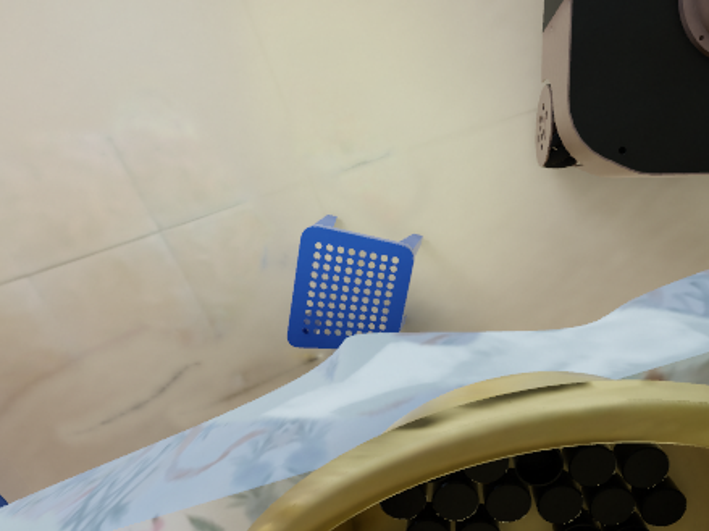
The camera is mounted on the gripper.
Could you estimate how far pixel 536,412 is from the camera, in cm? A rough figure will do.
16

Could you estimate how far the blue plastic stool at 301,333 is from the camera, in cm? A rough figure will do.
86

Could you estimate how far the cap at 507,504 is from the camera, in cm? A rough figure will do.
30

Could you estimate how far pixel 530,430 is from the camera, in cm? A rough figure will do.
16

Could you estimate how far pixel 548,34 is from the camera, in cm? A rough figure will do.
77

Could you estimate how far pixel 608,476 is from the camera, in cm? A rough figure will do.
28

